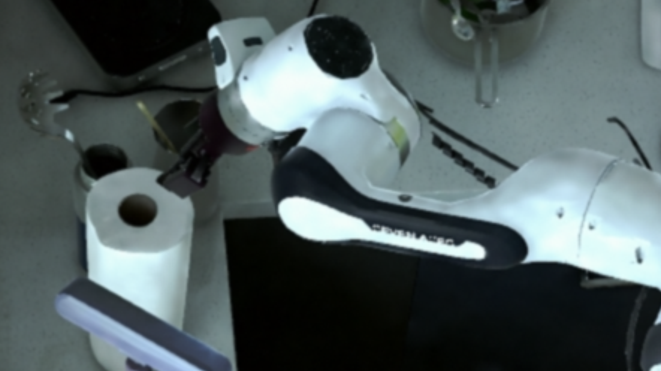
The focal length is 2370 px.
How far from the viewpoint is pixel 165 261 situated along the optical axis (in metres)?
2.57

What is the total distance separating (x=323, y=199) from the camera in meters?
2.25

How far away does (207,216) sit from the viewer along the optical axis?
2.89 meters

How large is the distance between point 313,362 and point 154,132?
641 millimetres

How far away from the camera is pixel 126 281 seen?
8.512ft

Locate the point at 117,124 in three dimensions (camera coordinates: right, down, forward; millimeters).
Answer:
(-267, -76, 2972)

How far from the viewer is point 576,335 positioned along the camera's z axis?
3.33 m

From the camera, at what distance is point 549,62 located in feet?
10.07

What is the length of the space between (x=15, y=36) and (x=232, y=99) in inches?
29.30

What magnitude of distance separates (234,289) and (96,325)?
0.96 m

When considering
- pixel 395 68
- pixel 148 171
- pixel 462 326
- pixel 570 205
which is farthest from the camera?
pixel 462 326

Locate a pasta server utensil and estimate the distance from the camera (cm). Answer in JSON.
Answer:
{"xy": [41, 124], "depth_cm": 260.0}

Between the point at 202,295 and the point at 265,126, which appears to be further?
the point at 202,295

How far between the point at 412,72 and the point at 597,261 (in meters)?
0.87

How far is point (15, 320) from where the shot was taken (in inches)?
110.61

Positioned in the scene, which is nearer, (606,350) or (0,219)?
(0,219)

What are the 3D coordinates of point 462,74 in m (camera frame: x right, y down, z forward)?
(0.171, -0.144, 3.049)

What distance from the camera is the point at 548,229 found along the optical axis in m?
2.21
